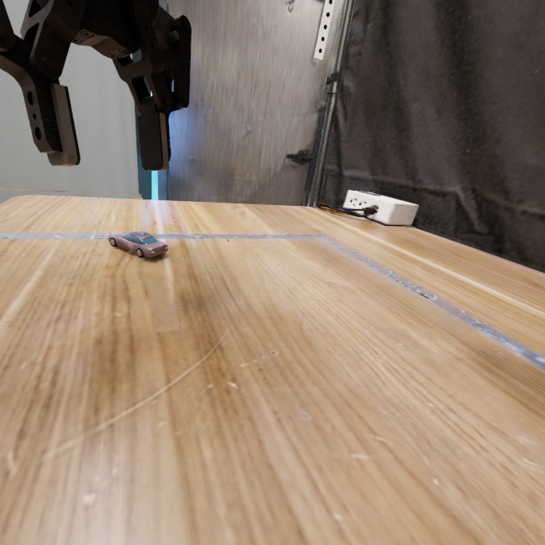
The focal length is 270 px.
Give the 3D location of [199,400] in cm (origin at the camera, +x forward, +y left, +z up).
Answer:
(13.4, 3.9, -6.5)

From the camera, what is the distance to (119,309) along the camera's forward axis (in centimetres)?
18.6

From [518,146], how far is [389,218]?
0.20 meters

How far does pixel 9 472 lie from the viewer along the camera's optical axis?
0.293 feet

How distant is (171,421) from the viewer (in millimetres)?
121

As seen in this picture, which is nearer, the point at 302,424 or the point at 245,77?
the point at 302,424

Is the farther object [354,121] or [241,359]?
[354,121]

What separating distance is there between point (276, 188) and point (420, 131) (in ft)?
4.54

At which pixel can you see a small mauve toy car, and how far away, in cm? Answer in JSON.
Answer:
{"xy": [136, 243], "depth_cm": 26.6}

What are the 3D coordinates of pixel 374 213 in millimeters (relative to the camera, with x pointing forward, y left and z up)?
(600, -205, 126)

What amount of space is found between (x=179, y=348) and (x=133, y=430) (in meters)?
0.06

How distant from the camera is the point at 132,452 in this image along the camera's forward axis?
106 mm

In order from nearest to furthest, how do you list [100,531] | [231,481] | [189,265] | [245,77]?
[100,531], [231,481], [189,265], [245,77]

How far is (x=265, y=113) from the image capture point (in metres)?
1.66

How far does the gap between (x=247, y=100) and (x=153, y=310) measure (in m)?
1.75

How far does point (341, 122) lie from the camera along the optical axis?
70.5 cm

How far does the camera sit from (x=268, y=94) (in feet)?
5.32

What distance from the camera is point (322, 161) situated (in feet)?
2.50
